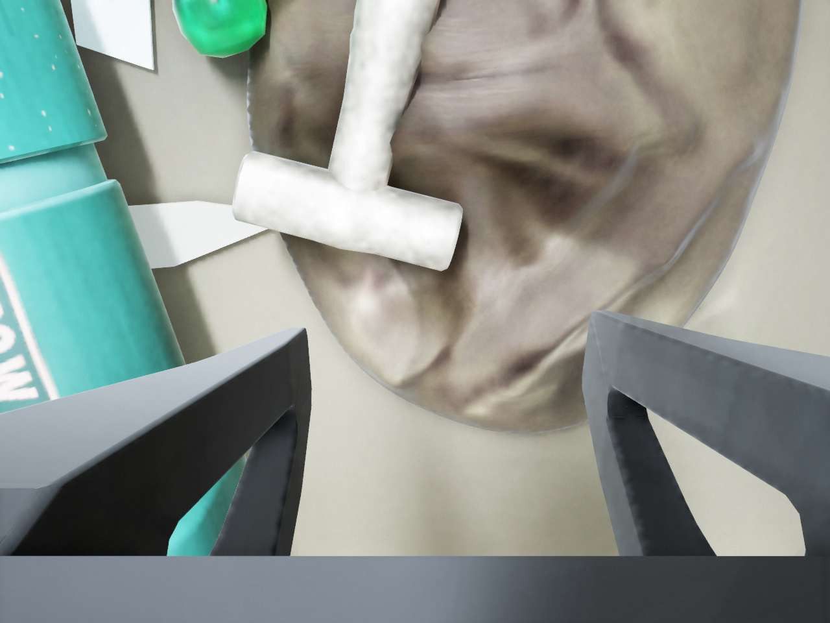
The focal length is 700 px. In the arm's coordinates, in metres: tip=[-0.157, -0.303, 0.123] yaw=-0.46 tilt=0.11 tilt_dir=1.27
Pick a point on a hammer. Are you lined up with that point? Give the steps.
Hammer: at (330, 213)
Going straight down, the gripper lands at: (439, 232)
Gap right in the picture ≈ -0.029 m
Gap up in the picture ≈ 0.005 m
Picture right, in the arm's axes = (cos(yaw), sin(yaw)) = (cos(-0.46), sin(-0.46)) = (0.896, -0.444)
Picture up, in the arm's axes = (-sin(yaw), cos(yaw)) = (0.444, 0.896)
Move = gap right · picture right + gap up · picture up = -0.029 · (0.896, -0.444) + 0.005 · (0.444, 0.896) = (-0.024, 0.017) m
New position = tip + move = (-0.157, -0.303) + (-0.024, 0.017) = (-0.181, -0.286) m
Length of the move = √((-0.024)² + 0.017²) = 0.029 m
Lined up (within 0.02 m)? 0.029 ≥ 0.02, so no
